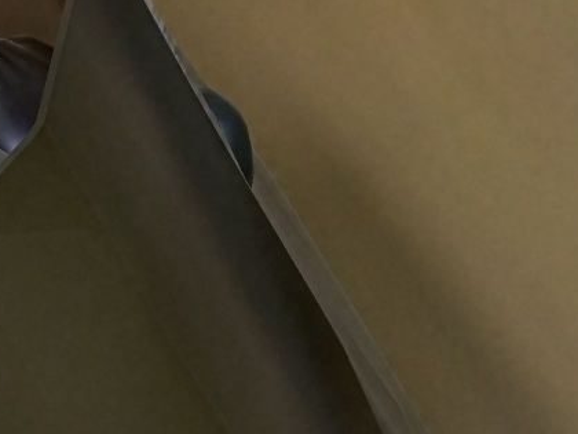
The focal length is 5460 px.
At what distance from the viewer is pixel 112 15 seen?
1206mm

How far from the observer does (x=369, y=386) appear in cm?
132.4

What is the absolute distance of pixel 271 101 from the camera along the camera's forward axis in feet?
4.626

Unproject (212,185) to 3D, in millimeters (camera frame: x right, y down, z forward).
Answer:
(-17, -7, 1226)

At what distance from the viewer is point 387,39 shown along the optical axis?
55.20 inches

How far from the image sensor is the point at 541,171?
142.2cm

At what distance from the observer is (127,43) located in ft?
3.968

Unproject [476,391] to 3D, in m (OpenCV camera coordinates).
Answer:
(0.050, 0.047, 1.453)

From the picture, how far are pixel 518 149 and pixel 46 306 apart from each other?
298mm

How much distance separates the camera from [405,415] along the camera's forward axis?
4.505 ft

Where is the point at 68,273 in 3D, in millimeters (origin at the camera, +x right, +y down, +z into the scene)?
(-46, 12, 1148)

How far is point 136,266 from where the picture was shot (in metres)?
1.166

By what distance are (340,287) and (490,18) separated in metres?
0.081

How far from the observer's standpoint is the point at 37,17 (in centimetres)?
138.2

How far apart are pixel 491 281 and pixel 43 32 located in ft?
0.467
